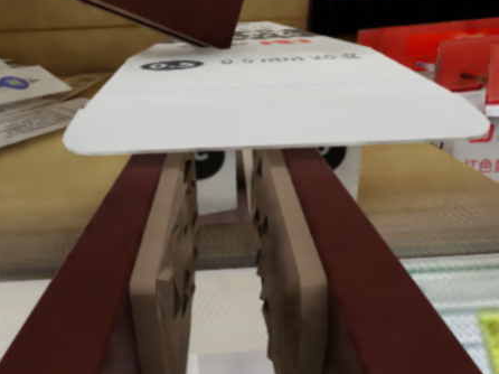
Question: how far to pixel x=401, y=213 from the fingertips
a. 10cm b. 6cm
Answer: b

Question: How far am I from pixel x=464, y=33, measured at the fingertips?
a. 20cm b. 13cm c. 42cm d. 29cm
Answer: d

